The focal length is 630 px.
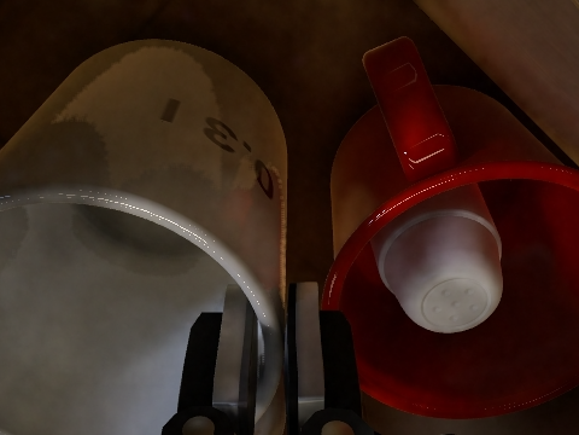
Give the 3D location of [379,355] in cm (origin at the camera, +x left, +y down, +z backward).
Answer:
(-2.8, 4.4, -20.0)

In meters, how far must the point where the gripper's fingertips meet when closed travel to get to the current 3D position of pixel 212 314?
0.02

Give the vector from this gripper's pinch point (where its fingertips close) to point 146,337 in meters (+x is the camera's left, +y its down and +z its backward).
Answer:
(0.040, 0.014, -0.045)

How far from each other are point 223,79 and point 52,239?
7.5cm

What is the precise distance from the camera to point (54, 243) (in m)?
0.20

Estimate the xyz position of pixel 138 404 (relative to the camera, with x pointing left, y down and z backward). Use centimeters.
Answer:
(4.1, 5.1, -17.0)

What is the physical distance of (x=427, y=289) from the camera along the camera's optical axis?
0.579 feet

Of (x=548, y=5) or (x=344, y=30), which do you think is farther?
(x=344, y=30)

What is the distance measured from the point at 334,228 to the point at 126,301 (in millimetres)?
72

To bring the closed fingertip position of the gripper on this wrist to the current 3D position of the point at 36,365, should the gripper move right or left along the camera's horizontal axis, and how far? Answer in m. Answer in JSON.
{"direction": "left", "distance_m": 0.063}

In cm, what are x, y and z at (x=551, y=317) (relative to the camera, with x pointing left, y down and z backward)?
(-8.4, 3.2, -20.4)

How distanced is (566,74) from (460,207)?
0.337 feet

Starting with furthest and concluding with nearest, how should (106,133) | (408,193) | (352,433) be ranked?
1. (408,193)
2. (106,133)
3. (352,433)

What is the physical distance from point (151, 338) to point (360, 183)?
79 millimetres

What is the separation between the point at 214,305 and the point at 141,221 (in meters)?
0.05

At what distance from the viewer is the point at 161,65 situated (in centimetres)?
17.4

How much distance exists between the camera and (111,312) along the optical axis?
0.20 m

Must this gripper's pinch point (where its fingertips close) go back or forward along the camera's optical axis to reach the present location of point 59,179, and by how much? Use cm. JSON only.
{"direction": "back", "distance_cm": 3.2}

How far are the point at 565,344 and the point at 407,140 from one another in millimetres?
88

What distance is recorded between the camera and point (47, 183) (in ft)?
0.38

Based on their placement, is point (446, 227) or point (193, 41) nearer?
point (446, 227)

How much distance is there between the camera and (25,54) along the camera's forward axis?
0.705 feet

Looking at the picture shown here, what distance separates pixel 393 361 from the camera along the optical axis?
202 mm

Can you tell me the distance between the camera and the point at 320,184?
0.798 ft

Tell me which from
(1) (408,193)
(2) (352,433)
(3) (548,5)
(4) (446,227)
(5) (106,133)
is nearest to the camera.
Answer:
(3) (548,5)

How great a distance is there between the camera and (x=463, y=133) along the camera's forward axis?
0.587ft
